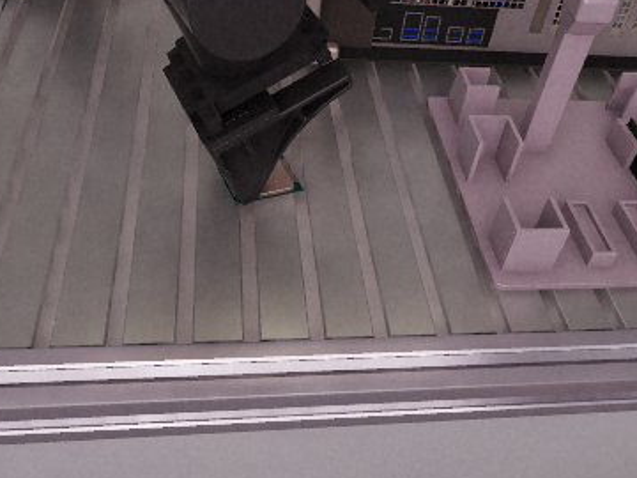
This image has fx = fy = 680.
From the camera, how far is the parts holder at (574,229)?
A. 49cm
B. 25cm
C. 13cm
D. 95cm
A
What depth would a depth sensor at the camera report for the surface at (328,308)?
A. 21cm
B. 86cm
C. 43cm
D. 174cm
C
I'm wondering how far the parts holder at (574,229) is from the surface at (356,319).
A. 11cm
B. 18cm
B
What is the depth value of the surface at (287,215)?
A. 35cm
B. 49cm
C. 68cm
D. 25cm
B
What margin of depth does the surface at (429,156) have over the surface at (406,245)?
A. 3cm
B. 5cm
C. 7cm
C
